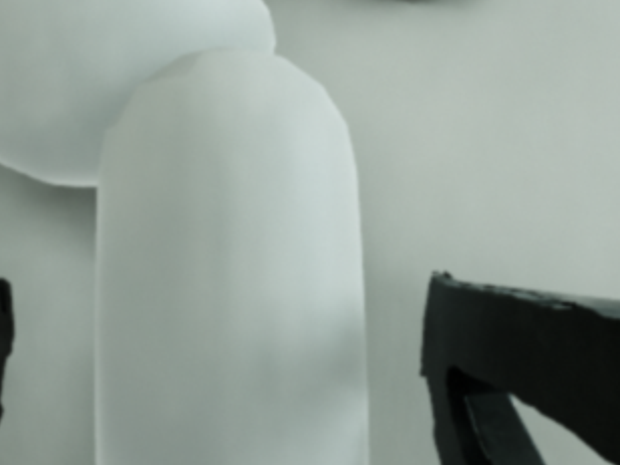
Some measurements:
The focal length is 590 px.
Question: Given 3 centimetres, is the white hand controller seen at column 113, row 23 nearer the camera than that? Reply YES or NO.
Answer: NO

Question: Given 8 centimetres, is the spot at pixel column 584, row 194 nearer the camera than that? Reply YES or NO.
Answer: NO

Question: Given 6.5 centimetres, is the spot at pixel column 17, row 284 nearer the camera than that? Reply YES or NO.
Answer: NO

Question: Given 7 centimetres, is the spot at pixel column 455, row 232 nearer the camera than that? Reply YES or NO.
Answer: NO

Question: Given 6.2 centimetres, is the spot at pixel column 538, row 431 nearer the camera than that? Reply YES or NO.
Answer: NO

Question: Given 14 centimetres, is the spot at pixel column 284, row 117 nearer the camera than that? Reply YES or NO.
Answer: YES

